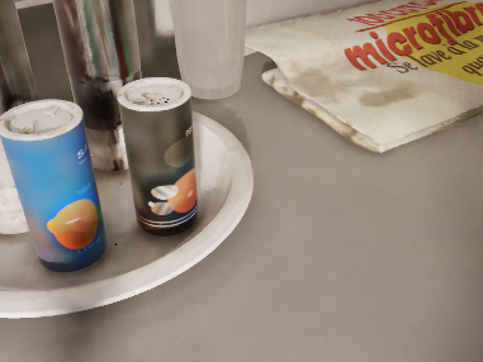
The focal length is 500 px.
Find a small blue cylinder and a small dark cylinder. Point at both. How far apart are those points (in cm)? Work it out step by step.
Small blue cylinder: at (57, 224), depth ≈ 26.2 cm
Small dark cylinder: at (167, 133), depth ≈ 27.0 cm
Gap across the image ≈ 7.5 cm
Depth gap = 27.0 - 26.2 = 0.8 cm
Distance = √(gap across the image² + depth gap²) = √(7.5² + 0.8²) = 7.5 cm
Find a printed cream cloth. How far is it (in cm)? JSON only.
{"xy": [364, 58], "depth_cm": 52.7}
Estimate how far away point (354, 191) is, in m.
0.357
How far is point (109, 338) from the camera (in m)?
0.250
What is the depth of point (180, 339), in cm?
25.0
